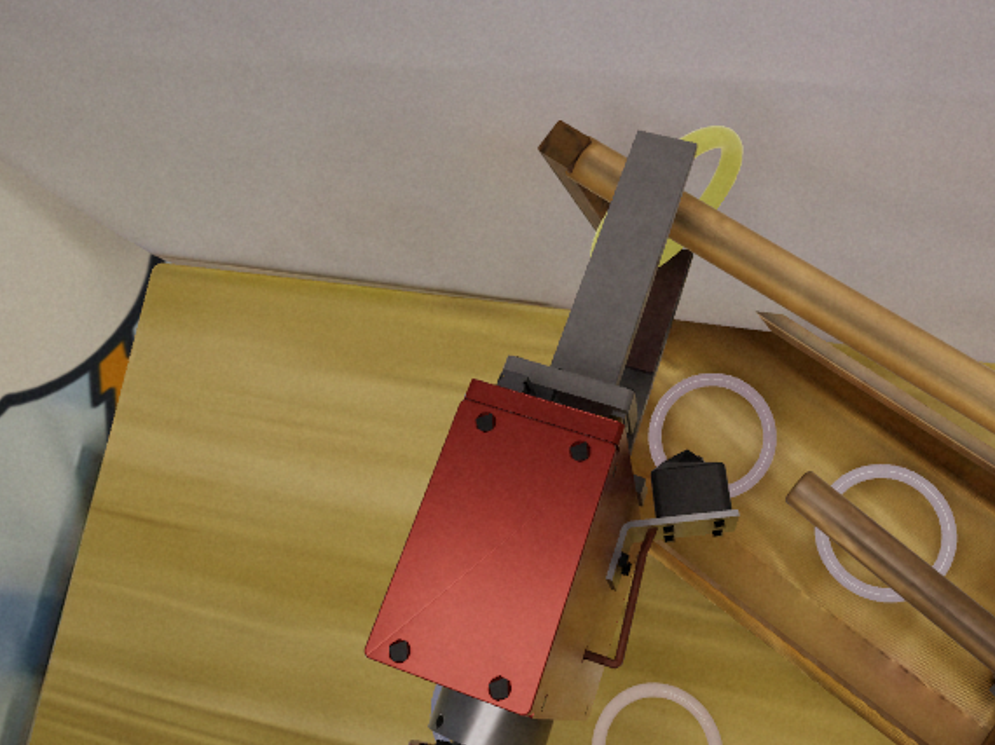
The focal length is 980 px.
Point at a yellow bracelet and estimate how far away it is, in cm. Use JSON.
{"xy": [716, 189], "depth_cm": 37.7}
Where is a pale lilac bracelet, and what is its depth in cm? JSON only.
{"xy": [950, 539], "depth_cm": 51.2}
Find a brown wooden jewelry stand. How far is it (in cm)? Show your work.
Location: (943, 670)
Endpoints: (784, 657), (961, 427)
Apparent size = sqrt((961 - 784)**2 + (657 - 427)**2) = 290 px
Physical size ~ 14.8 cm
Distance = focal length * physical size / apparent size = 980 * 14.8 / 290 = 50.0 cm
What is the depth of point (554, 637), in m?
0.229
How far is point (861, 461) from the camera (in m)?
0.540
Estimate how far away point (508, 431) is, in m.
0.249
